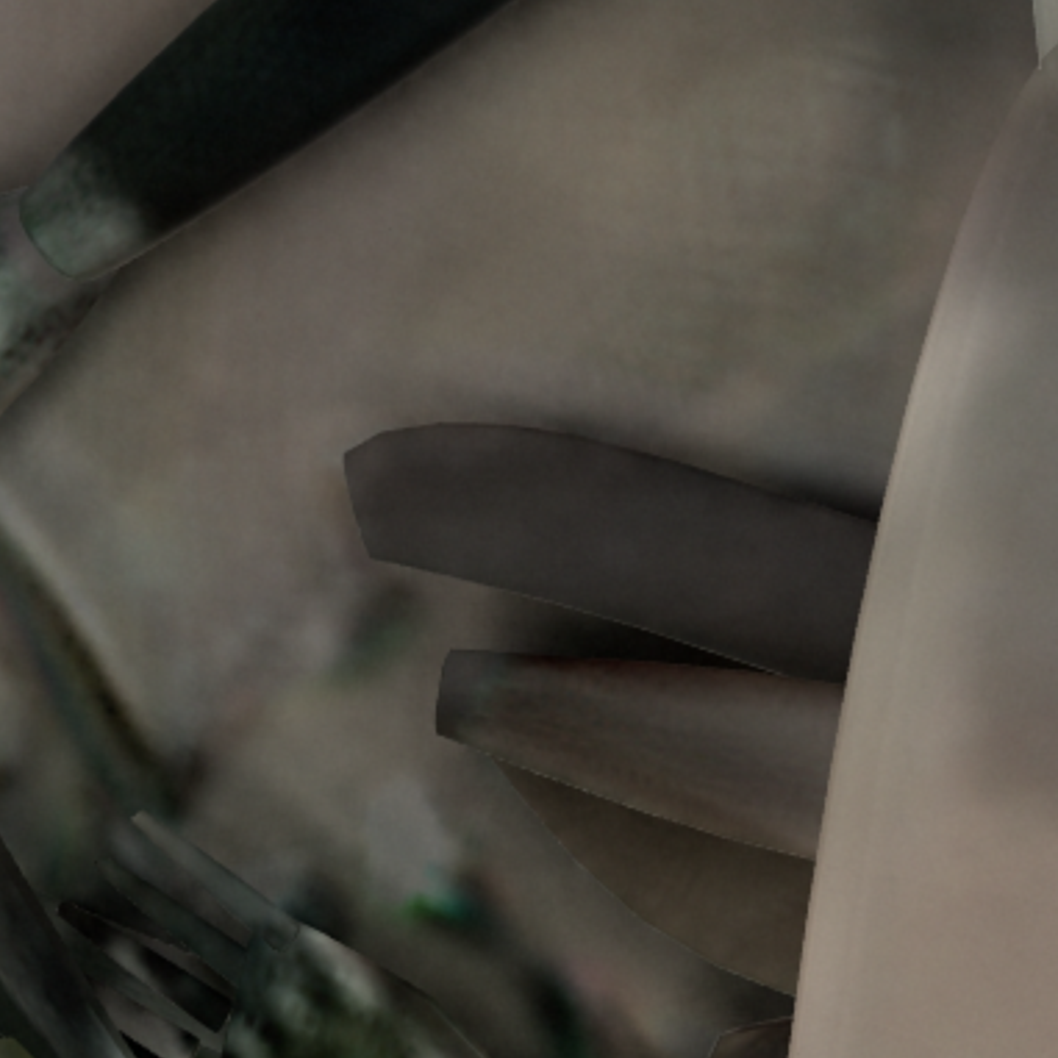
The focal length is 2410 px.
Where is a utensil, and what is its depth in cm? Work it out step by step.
Pixel: (740, 767)
Opposite edges: (622, 804), (646, 661)
Span in the image = √((646 - 622)² + (804 - 661)²) = 145 px
Actual span ≈ 1.3 cm
Depth = focal length × actual span / span in the image = 2410 × 1.3 / 145 = 21.6 cm
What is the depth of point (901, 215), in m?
0.209
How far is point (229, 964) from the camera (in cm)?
21.4
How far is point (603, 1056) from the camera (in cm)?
22.9
